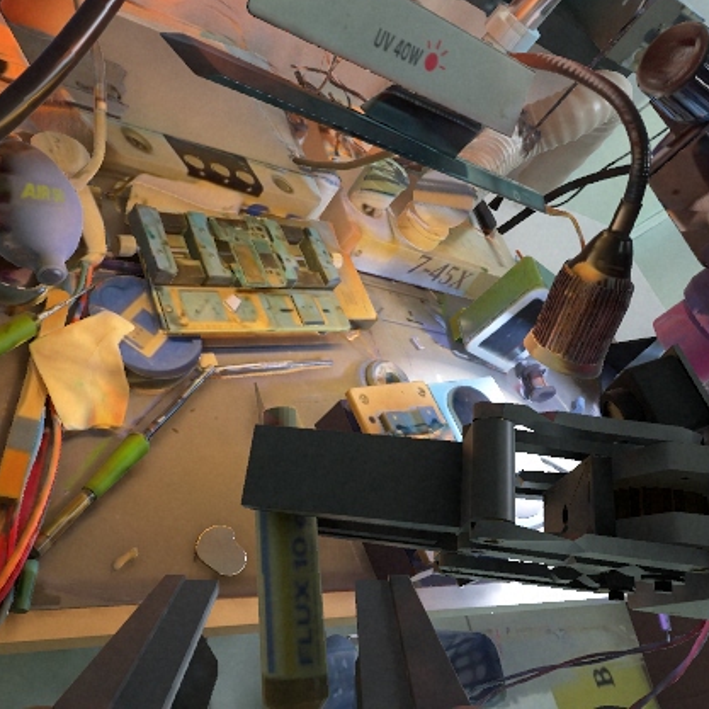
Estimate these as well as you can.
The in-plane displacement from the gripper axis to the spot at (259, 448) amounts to 0.4 inches to the left and 1.3 inches up.
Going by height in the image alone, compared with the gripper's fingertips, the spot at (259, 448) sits higher.
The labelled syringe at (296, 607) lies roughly 1.3 inches from the fingertips.
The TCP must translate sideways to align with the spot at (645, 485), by 3.7 inches to the right.
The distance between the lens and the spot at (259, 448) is 7.4 inches.
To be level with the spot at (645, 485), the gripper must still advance 1.1 inches.
